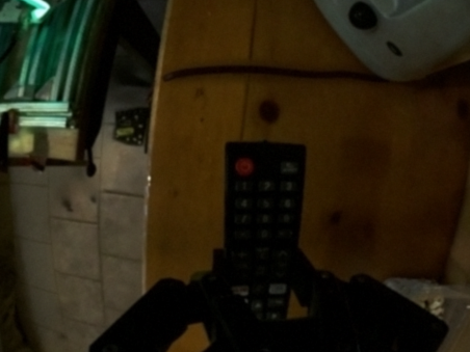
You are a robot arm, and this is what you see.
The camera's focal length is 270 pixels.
The side-to-side move that centers the gripper on the power cord @ (363, 76) is 12 cm right.
In the eye-in-hand camera, the up/down gap between the gripper's aim and the power cord @ (363, 76) is 15 cm up.
The camera is separated from the power cord @ (363, 76) by 21 cm.
